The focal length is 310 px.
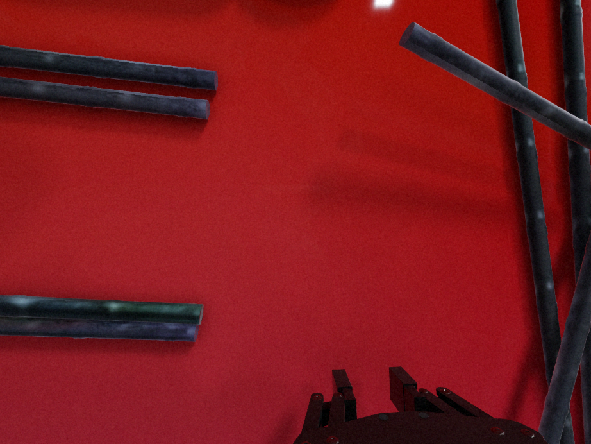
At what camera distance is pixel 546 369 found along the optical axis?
221 mm

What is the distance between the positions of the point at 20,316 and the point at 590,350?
367mm

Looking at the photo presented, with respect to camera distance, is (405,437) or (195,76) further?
(195,76)

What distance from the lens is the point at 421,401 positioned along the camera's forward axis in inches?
5.79

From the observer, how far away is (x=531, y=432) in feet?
0.367

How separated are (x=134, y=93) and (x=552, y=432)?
1.077 feet

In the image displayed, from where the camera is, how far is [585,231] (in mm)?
209

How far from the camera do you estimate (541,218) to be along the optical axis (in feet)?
0.672

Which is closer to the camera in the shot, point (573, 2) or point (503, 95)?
point (503, 95)

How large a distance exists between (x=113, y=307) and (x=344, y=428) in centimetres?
14.6

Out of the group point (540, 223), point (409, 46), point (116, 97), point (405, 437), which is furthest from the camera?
point (540, 223)

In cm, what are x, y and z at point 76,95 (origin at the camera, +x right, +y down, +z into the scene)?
(-12.5, -7.3, 17.6)

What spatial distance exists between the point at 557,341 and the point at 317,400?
181 millimetres

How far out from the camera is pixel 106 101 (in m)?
0.178

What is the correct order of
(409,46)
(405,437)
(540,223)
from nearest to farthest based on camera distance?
(405,437) → (409,46) → (540,223)

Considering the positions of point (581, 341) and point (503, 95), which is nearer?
point (503, 95)

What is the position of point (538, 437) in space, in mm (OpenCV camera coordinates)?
(85, 74, 110)

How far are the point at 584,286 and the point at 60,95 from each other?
13.44 inches

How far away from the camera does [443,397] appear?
0.151 meters

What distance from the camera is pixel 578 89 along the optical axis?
0.201 metres

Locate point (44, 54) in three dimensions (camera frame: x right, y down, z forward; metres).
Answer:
(-0.141, -0.095, 0.173)

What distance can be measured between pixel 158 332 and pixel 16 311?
78 mm

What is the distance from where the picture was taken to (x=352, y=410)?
0.479 ft
